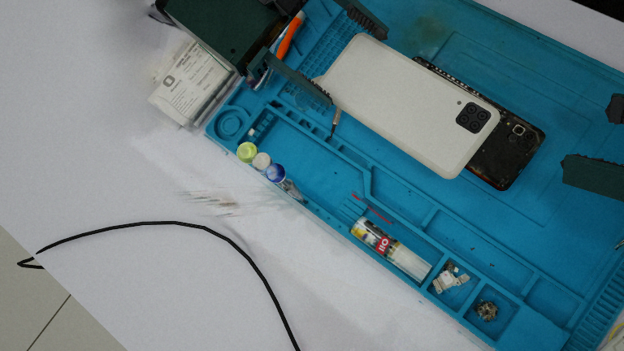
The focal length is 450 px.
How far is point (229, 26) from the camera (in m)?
0.42
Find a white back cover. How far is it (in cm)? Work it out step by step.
Pixel: (380, 92)
Edges: (338, 56), (477, 148)
Span in pixels = sqrt((477 - 338)**2 + (148 - 56)**2) = 167 px
Real span ~ 16.5 cm
Distance from the camera = focal length * real span / span in pixels = 450 * 16.5 / 167 = 44.5 cm
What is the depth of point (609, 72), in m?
0.47
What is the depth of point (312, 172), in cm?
50.6
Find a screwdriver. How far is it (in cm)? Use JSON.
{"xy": [245, 152], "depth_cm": 38.3}
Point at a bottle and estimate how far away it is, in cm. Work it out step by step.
Pixel: (414, 269)
Edges: (355, 223), (426, 274)
Span in pixels = sqrt((426 - 355)**2 + (274 - 223)**2) = 87 px
Real span ~ 8.4 cm
Distance from the camera = focal length * real span / span in pixels = 450 * 8.4 / 87 = 43.4 cm
